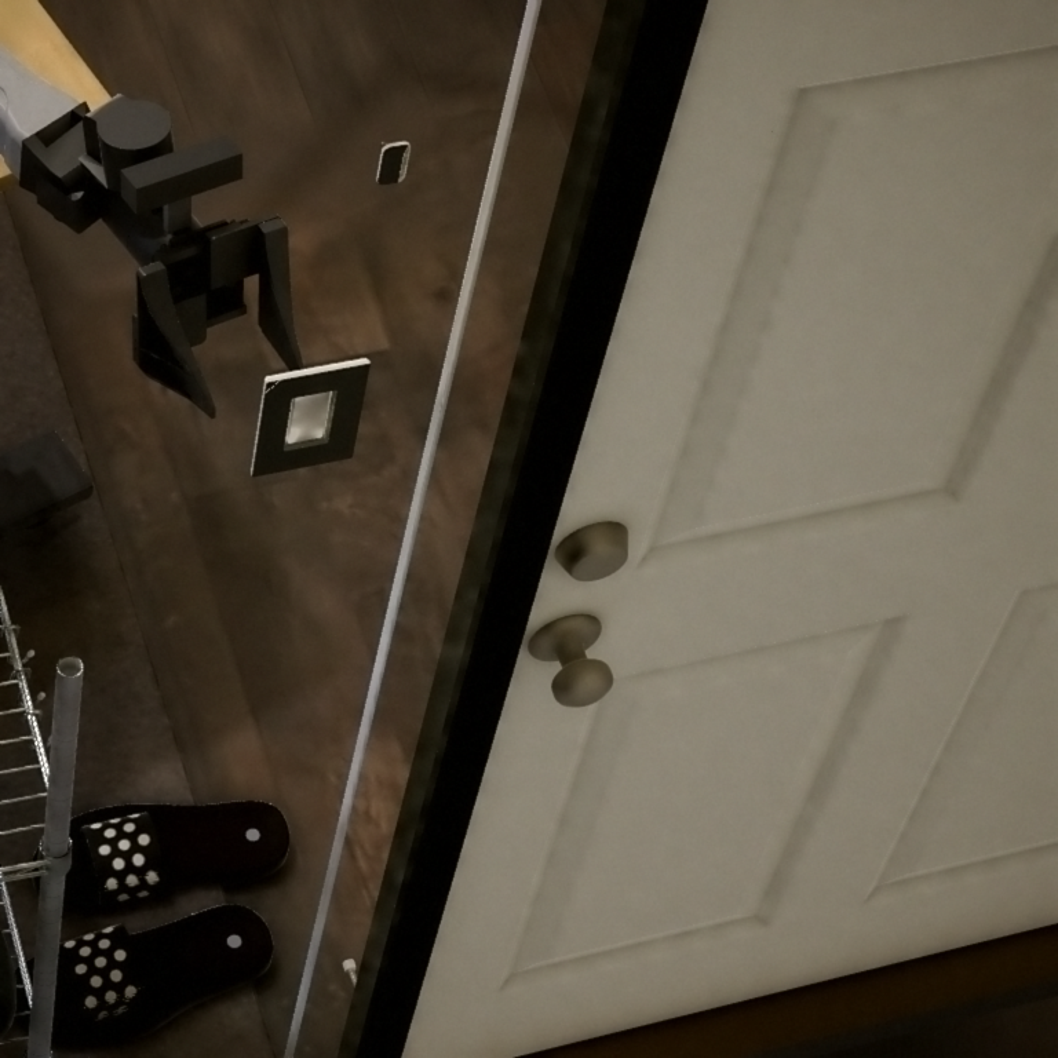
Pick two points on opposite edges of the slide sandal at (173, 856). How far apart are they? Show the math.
Real size ≈ 9.5 cm
Endpoints: (163, 804), (179, 887)
Apparent size = √((179 − 163)² + (887 − 804)²) = 85 px
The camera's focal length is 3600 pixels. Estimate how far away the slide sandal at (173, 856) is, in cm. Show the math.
Depth = focal length × real size ÷ apparent size = 3600 × 9.5 ÷ 85 = 402.4 cm
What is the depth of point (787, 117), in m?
2.478
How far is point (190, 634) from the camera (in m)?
4.037
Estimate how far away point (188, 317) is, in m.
2.740
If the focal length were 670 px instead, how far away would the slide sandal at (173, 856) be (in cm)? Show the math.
Depth = focal length × real size ÷ apparent size = 670 × 9.5 ÷ 85 = 74.9 cm
